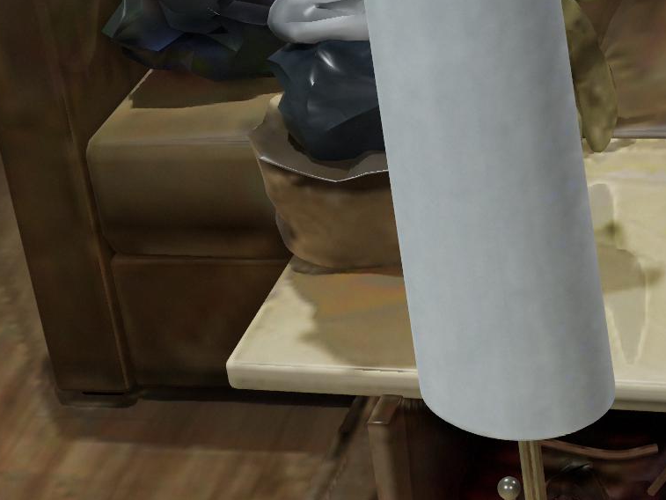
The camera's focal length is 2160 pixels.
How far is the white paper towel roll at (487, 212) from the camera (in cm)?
88.6
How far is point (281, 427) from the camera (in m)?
2.799
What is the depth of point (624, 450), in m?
2.287
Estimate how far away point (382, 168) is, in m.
2.225
